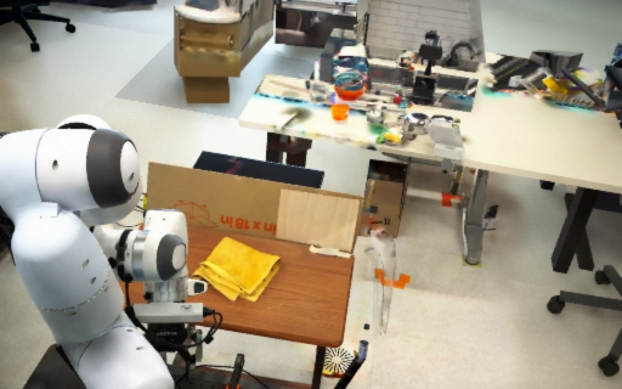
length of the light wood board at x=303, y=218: 0.2 metres
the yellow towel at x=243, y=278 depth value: 1.7 metres
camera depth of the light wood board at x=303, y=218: 1.9 metres
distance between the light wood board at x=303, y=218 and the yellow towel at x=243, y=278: 0.3 metres
